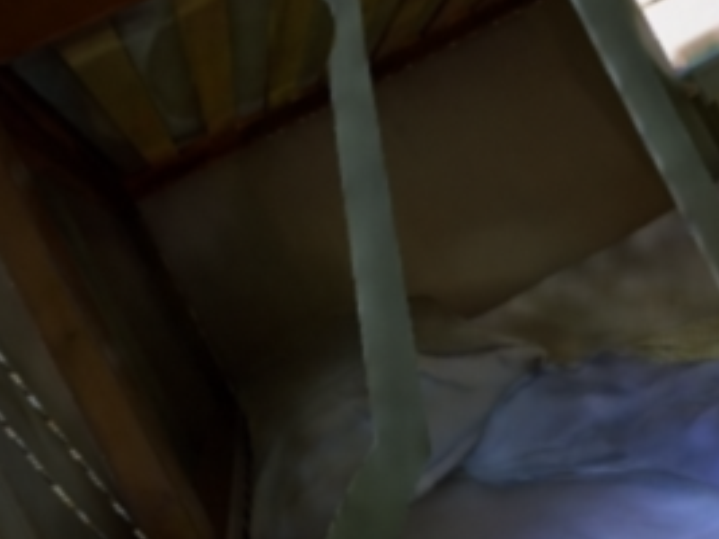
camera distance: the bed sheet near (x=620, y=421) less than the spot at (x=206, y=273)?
Yes
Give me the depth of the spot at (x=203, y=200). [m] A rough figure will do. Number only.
1.8
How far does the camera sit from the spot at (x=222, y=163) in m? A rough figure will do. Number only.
1.8
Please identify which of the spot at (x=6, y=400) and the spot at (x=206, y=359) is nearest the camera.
spot at (x=6, y=400)
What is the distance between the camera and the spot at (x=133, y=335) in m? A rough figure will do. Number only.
1.7
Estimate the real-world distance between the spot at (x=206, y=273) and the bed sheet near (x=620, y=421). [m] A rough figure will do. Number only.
1.2
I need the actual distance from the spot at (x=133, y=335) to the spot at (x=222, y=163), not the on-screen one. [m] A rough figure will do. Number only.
0.4
